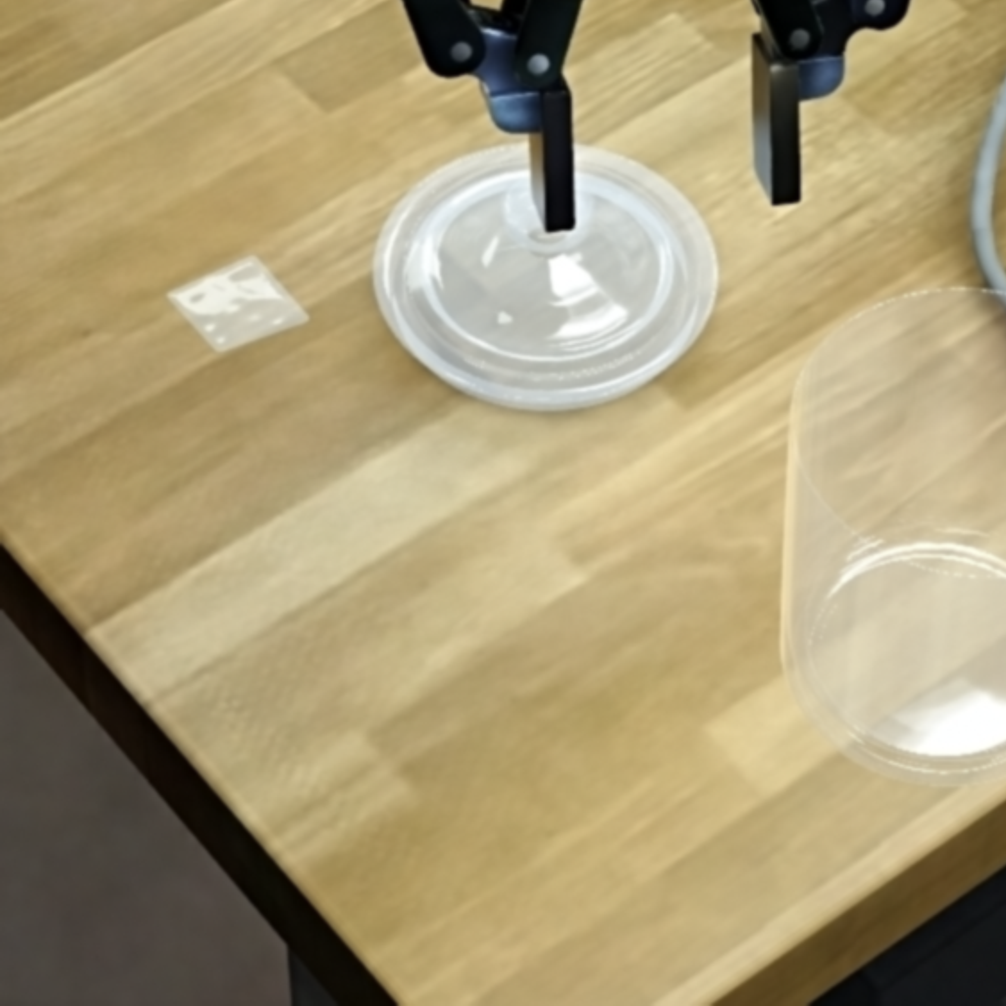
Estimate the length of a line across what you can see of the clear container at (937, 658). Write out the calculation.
Physical size ≈ 12.2 cm
Opposite edges: (957, 786), (982, 289)
Apparent size = sqrt((982 - 957)^2 + (786 - 289)^2) = 498 px
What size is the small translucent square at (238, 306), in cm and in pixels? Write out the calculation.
Physical size ≈ 2.7 cm
Opposite edges: (193, 326), (282, 287)
Apparent size = sqrt((282 - 193)^2 + (326 - 287)^2) = 97 px
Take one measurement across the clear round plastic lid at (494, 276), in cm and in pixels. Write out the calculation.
Physical size ≈ 9.3 cm
Opposite edges: (373, 276), (717, 276)
Apparent size = 717 - 373 = 344 px
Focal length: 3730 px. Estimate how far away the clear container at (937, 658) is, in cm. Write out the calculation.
Distance from the camera = focal length * physical size / apparent size = 3730 * 12.2 / 498 = 91.4 cm
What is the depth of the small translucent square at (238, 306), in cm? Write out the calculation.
Distance from the camera = focal length * physical size / apparent size = 3730 * 2.7 / 97 = 103.8 cm
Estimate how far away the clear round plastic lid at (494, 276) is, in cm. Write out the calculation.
Distance from the camera = focal length * physical size / apparent size = 3730 * 9.3 / 344 = 100.8 cm
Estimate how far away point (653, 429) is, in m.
0.992
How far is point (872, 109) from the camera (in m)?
1.068
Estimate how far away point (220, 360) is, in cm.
100.0
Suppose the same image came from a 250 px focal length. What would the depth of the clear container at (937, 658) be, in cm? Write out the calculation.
Distance from the camera = focal length * physical size / apparent size = 250 * 12.2 / 498 = 6.1 cm
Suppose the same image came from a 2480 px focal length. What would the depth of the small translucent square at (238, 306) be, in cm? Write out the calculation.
Distance from the camera = focal length * physical size / apparent size = 2480 * 2.7 / 97 = 69.0 cm
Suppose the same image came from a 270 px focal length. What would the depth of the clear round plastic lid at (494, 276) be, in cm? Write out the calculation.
Distance from the camera = focal length * physical size / apparent size = 270 * 9.3 / 344 = 7.3 cm
